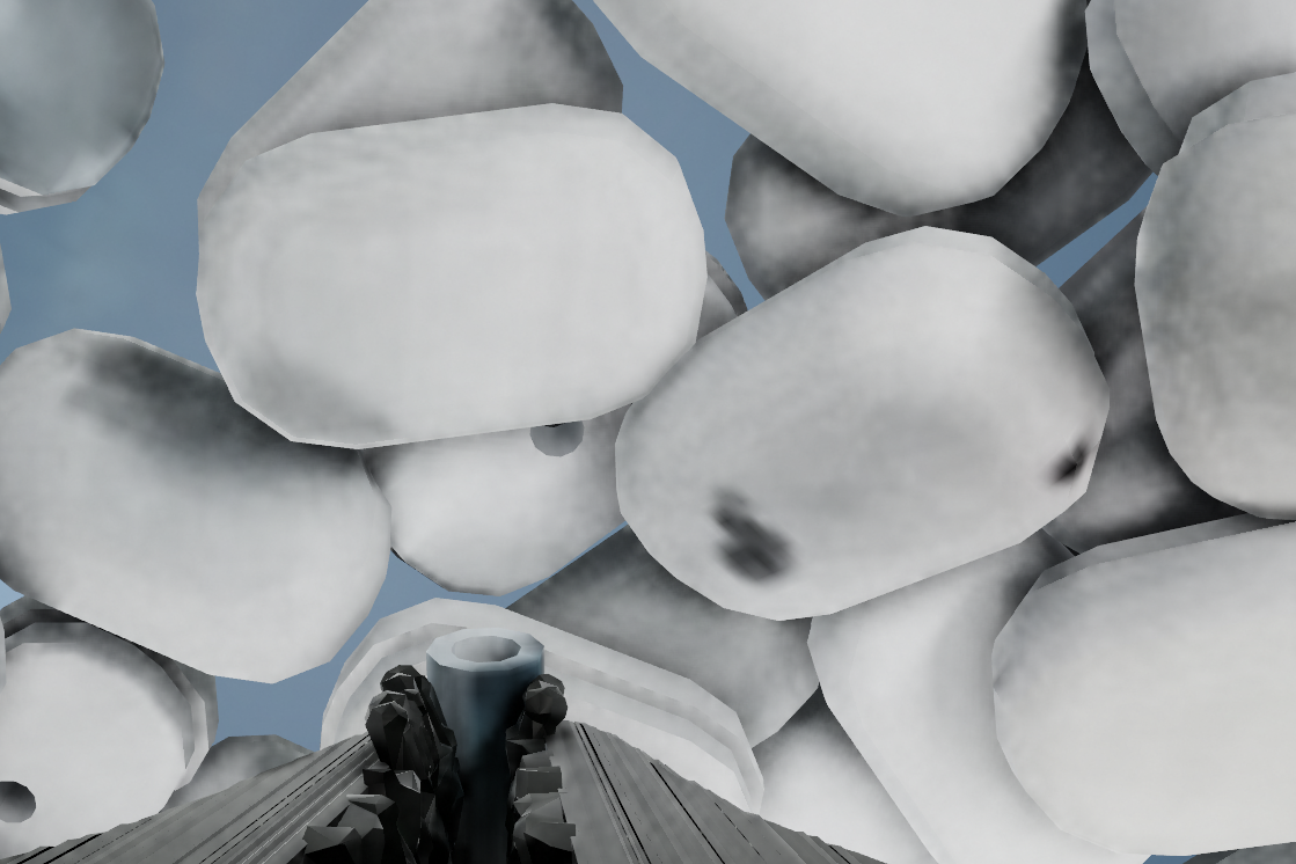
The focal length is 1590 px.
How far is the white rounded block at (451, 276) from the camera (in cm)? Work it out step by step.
Physical size ≈ 3.2 cm
Endpoints: (199, 308), (703, 245)
Apparent size = sqrt((703 - 199)^2 + (308 - 245)^2) = 508 px
Distance = focal length * physical size / apparent size = 1590 * 3.2 / 508 = 10.0 cm
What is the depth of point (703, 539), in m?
0.104
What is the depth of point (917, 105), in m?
0.094
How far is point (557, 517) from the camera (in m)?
0.118
